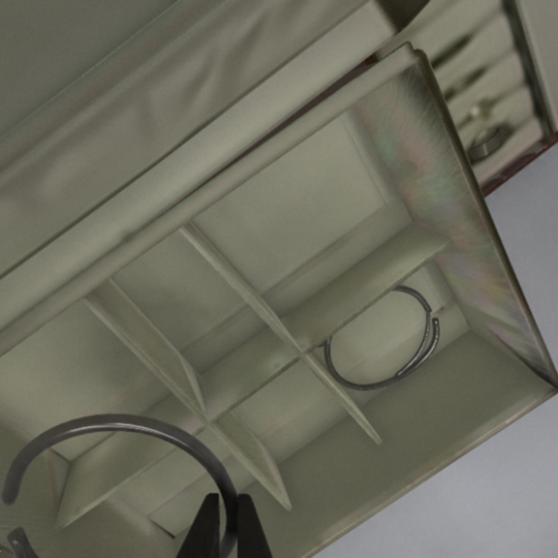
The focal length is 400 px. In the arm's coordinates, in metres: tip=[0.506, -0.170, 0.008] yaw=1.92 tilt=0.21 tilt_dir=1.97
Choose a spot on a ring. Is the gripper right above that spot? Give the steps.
Ring: at (475, 153)
Spot straight below the gripper: (192, 335)
Gap right in the image: about 0.132 m
Gap up in the image: about 0.089 m
Image right, in the arm's axes = (cos(yaw), sin(yaw)) = (cos(1.92), sin(1.92)) = (-0.342, 0.940)
Image up, in the arm's axes = (-sin(yaw), cos(yaw)) = (-0.940, -0.342)
Move = gap right * image right + gap up * image up = 0.132 * (-0.342, 0.940) + 0.089 * (-0.940, -0.342) = (-0.129, 0.094) m
Target = tip + move = (0.506, -0.170) + (-0.129, 0.094) = (0.377, -0.076) m
Length of the move = sqrt((-0.129)^2 + 0.094^2) = 0.160 m
Lined up (within 0.02 m)? 0.160 >= 0.02, so no
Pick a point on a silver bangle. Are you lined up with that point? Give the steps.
Silver bangle: at (402, 372)
Spot straight below the gripper: (192, 335)
Gap right in the image: about 0.125 m
Gap up in the image: about -0.038 m
Image right, in the arm's axes = (cos(yaw), sin(yaw)) = (cos(1.92), sin(1.92)) = (-0.342, 0.940)
Image up, in the arm's axes = (-sin(yaw), cos(yaw)) = (-0.940, -0.342)
Move = gap right * image right + gap up * image up = 0.125 * (-0.342, 0.940) + (-0.038) * (-0.940, -0.342) = (-0.007, 0.130) m
Target = tip + move = (0.506, -0.170) + (-0.007, 0.130) = (0.499, -0.040) m
Length of the move = sqrt((-0.007)^2 + 0.130^2) = 0.130 m
Lined up (within 0.02 m)? 0.130 >= 0.02, so no
